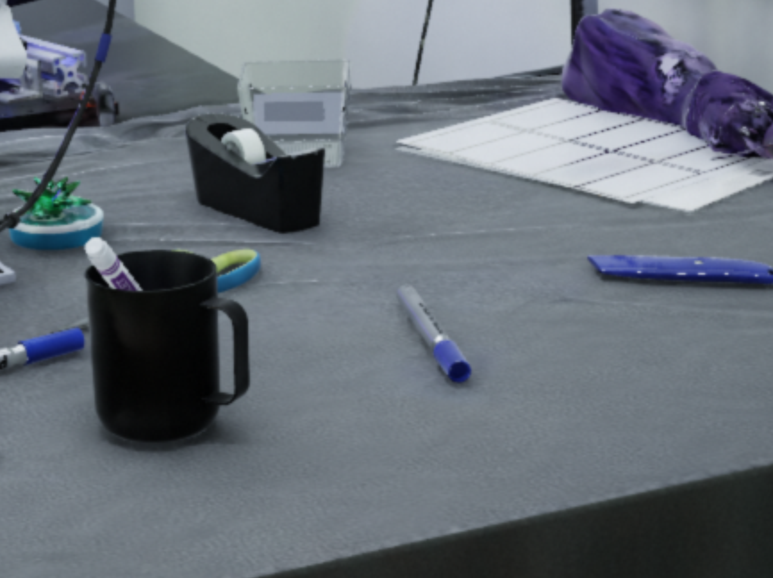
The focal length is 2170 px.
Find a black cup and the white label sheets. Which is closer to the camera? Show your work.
Black cup: pixel (138, 389), depth ≈ 132.5 cm
White label sheets: pixel (600, 148), depth ≈ 192.7 cm
Compare the depths: 132.5 < 192.7
Answer: black cup
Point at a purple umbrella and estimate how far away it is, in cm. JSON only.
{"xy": [623, 41], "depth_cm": 203.6}
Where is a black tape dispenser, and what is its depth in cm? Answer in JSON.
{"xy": [225, 156], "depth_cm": 178.6}
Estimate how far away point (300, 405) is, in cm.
139.9
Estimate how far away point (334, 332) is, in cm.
152.4
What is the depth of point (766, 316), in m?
1.52
